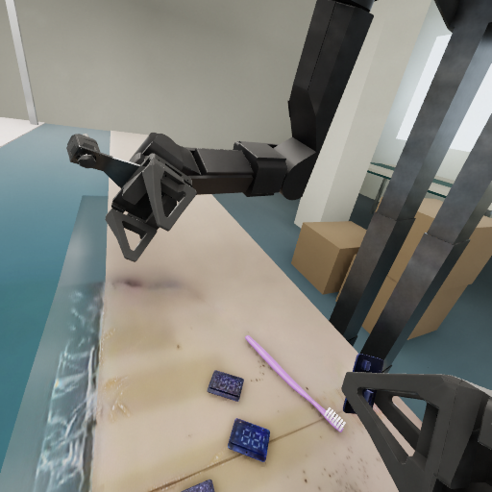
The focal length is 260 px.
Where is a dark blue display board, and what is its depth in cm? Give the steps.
Position in the image: (239, 442)
Endpoints: (230, 432), (267, 446)
Size in pixels = sqrt((267 - 230)^2 + (446 - 432)^2) = 40 px
True size ≈ 4.4 cm
Depth = focal length * true size / size in pixels = 260 * 4.4 / 40 = 28.6 cm
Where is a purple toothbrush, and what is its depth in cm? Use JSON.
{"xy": [330, 418], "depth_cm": 32.1}
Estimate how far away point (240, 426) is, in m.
0.299
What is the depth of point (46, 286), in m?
0.463
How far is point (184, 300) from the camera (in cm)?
48.4
